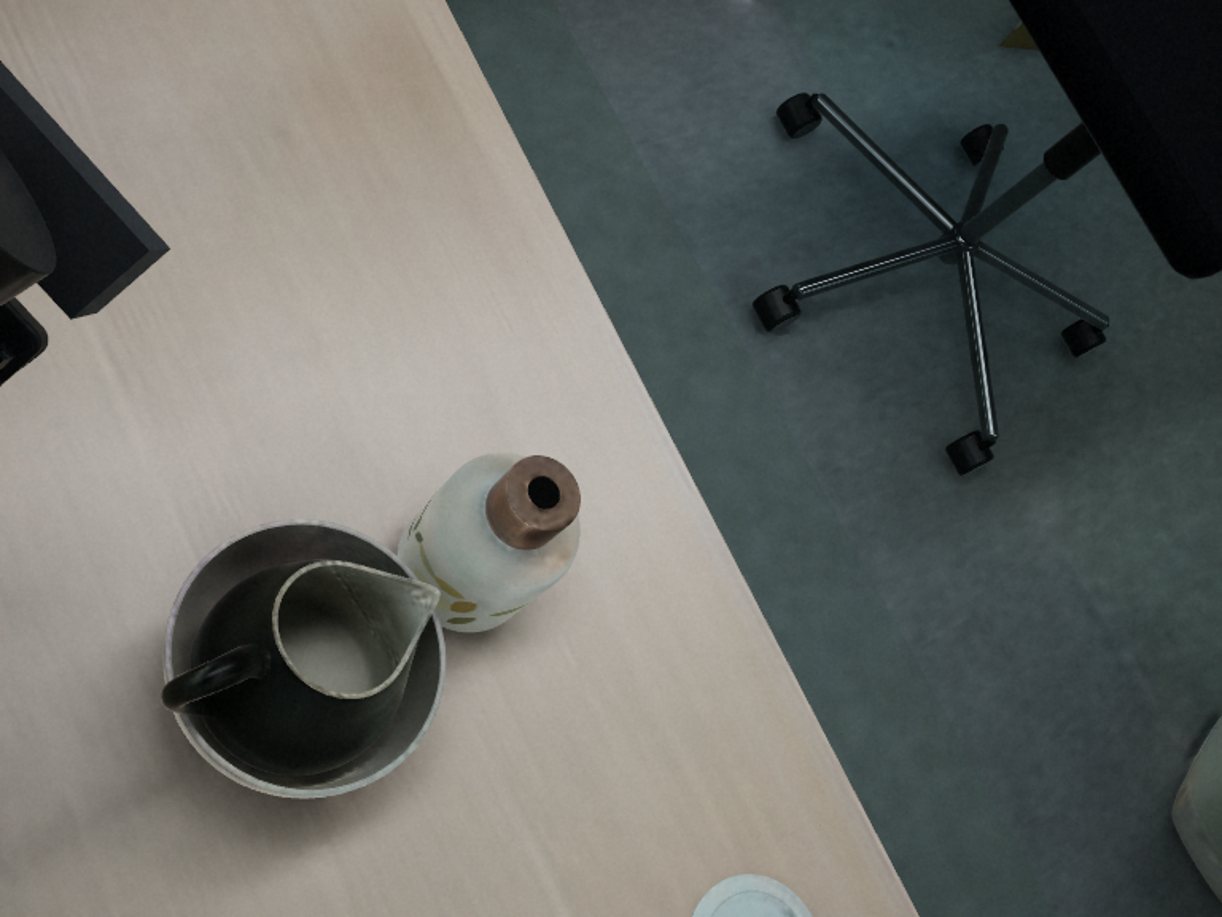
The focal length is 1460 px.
How wide does the black pitcher at (333, 682) measure?
1. 8.5cm
2. 25.5cm
3. 14.8cm
Answer:
1.
Measure how far the office chair at (1138, 113) and the black pitcher at (333, 682) are from each other.
1. 52.5cm
2. 113.3cm
Answer:
2.
Estimate how far from the lens the black pitcher at (333, 682) is.
1. 130.6cm
2. 91.6cm
3. 64.3cm
4. 45.1cm
Answer:
3.
